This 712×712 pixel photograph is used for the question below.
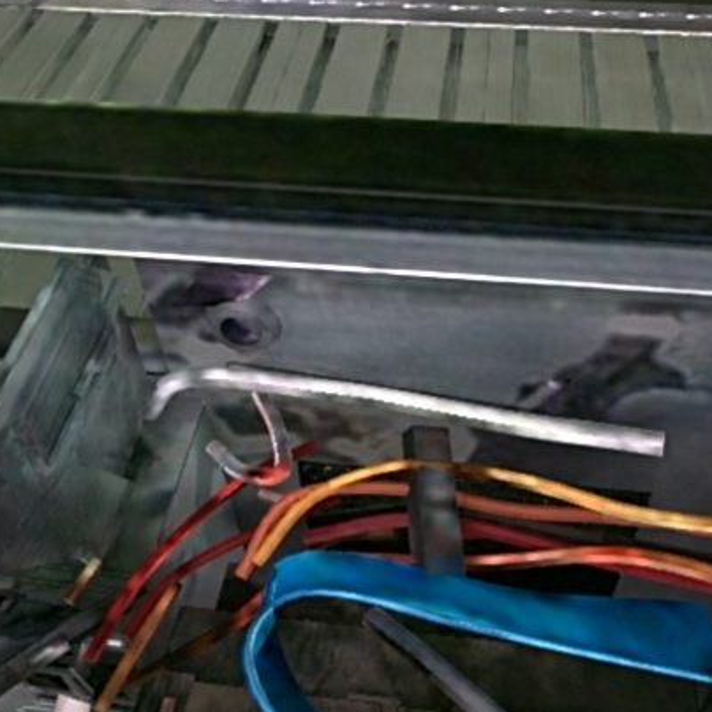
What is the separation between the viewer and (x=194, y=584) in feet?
0.690

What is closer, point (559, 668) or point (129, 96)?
point (559, 668)

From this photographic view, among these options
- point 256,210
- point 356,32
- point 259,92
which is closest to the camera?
point 256,210

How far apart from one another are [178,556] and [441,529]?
7.8 centimetres

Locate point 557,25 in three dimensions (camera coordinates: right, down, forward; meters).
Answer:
(0.127, -0.208, 0.536)

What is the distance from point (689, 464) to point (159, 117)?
14.1 centimetres

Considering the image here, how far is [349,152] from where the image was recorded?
0.510 ft

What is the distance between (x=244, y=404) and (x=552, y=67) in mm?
375

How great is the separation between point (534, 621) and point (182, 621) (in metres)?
0.080

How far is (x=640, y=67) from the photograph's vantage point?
49.8 cm

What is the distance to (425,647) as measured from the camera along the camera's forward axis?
14.2 centimetres

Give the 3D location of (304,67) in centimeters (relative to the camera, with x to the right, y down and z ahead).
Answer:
(-3.1, -17.2, 51.2)

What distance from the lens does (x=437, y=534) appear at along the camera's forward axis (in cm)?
14.3

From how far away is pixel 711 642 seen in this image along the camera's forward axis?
0.135 meters

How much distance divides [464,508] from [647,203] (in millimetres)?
61

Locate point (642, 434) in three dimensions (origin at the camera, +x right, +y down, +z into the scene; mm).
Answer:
(48, 13, 143)

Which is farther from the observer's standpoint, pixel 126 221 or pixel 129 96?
pixel 129 96

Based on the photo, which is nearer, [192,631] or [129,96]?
[192,631]

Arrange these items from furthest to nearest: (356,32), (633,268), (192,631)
(356,32)
(192,631)
(633,268)

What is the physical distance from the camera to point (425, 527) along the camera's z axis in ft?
0.472

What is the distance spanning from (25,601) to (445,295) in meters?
0.103

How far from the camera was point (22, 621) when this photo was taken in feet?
0.555

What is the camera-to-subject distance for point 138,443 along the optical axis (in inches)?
7.82
